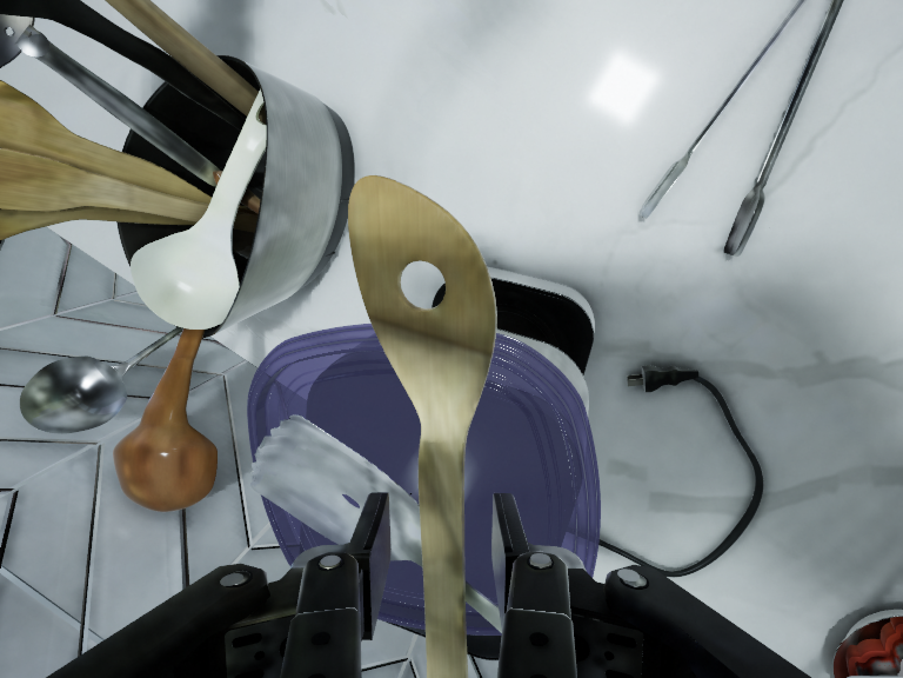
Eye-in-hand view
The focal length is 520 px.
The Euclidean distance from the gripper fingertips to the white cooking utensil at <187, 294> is 13.7 inches.
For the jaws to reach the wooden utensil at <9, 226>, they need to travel 10.9 inches left, 4.1 inches up and 7.3 inches forward.
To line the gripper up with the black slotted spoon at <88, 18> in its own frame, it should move 7.3 inches left and 8.1 inches up.
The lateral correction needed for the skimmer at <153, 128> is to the left.
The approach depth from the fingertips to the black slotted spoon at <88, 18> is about 5.5 inches.
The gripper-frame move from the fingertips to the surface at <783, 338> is 11.0 inches right, 0.8 inches up and 10.8 inches forward.
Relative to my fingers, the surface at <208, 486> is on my left.
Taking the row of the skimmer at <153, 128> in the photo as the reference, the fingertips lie below it.
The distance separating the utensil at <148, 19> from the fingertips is 12.6 inches.
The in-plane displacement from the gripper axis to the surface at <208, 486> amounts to 7.1 inches left and 3.4 inches down.
